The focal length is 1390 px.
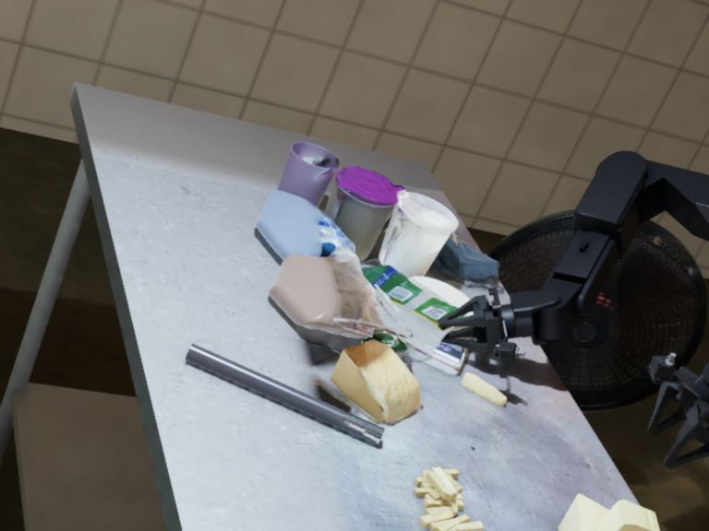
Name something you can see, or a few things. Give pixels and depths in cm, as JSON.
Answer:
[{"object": "brownish plastic bag", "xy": [340, 293], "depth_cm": 218.0}, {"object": "light blue packet", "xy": [314, 229], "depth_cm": 234.1}, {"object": "dark gray tube", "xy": [366, 427], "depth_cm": 196.9}, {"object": "white plastic tub", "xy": [410, 228], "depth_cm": 240.5}, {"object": "tan wedge-shaped block", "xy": [399, 393], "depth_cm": 206.2}]

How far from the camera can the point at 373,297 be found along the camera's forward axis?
2.245 meters

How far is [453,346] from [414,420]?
0.776ft

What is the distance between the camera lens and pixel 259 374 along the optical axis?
197.4cm

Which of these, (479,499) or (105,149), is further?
(105,149)

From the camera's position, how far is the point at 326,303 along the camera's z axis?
2.148 metres

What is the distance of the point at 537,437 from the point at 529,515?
8.48 inches

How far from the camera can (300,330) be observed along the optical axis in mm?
2173

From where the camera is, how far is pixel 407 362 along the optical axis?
2214 millimetres

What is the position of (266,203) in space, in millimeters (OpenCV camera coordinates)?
(-154, -109, 2428)

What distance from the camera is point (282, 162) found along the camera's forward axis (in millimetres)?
2685

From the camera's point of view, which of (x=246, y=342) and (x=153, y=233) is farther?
(x=153, y=233)

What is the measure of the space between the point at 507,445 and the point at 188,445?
21.31 inches

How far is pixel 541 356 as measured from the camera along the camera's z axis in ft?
7.888

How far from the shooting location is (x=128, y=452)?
2852 millimetres

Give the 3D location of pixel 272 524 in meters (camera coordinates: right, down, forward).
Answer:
(-0.103, 0.325, 1.744)

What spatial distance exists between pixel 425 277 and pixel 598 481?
489 millimetres

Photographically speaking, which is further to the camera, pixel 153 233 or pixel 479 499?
pixel 153 233
